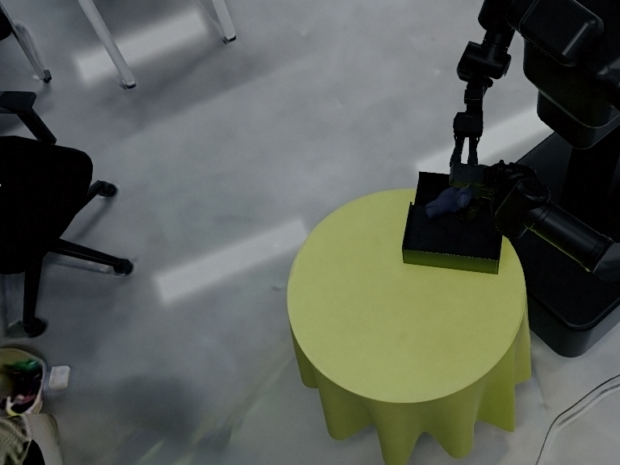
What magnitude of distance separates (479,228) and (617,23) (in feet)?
1.963

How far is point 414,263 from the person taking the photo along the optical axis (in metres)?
2.047

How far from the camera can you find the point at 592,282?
236.6cm

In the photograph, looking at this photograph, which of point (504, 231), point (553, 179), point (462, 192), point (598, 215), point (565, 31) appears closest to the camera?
point (565, 31)

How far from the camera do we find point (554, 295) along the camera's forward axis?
7.758ft

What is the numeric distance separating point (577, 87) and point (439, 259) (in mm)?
551

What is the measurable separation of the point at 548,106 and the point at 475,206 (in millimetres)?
303

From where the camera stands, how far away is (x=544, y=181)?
2.575 meters

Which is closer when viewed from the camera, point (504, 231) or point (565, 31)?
point (565, 31)

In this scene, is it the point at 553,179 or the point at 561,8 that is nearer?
the point at 561,8

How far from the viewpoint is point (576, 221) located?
5.409 ft

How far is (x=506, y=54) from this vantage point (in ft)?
7.050

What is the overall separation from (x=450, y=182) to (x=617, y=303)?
0.868 metres

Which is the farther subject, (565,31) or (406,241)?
(406,241)

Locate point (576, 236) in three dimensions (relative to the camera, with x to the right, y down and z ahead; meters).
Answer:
(0.559, 0.009, 1.634)

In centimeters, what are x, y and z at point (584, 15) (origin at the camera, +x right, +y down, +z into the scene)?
(54.4, -42.9, 154.3)

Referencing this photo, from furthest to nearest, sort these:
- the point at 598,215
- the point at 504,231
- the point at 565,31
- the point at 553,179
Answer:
the point at 553,179
the point at 598,215
the point at 504,231
the point at 565,31

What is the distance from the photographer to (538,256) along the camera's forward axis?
243.9 cm

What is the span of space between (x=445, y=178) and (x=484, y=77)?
0.302 metres

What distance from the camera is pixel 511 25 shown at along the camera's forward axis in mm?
1805

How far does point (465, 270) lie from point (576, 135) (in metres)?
0.434

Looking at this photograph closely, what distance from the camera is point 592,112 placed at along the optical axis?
5.634ft

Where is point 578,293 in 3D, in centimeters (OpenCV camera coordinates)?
(81.1, 18.4, 235.5)
